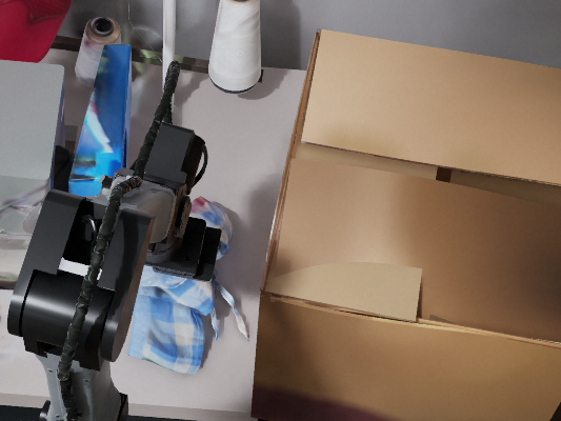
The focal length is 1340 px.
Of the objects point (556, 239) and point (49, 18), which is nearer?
point (556, 239)

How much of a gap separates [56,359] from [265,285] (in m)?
0.30

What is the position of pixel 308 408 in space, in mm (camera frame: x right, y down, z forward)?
(34, 239, 1608)

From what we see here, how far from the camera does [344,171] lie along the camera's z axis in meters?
1.43

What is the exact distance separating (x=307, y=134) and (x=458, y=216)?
187 millimetres

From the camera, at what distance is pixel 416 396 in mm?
1503

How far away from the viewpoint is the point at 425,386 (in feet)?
4.84

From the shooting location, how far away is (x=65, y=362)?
106.8 cm

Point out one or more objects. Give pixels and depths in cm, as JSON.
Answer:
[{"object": "white thread cone", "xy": [237, 42], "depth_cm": 177.7}]

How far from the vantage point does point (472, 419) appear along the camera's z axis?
154.5cm

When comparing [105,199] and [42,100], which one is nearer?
[105,199]

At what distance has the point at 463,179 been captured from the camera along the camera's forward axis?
146.1 cm

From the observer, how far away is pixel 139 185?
1.24 metres

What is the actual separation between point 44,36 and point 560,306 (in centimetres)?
76.7

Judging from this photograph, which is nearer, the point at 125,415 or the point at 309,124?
the point at 125,415

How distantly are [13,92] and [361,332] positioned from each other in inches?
21.95

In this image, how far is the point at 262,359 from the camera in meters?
1.51

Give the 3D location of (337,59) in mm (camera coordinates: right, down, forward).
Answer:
(64, -171, 1512)
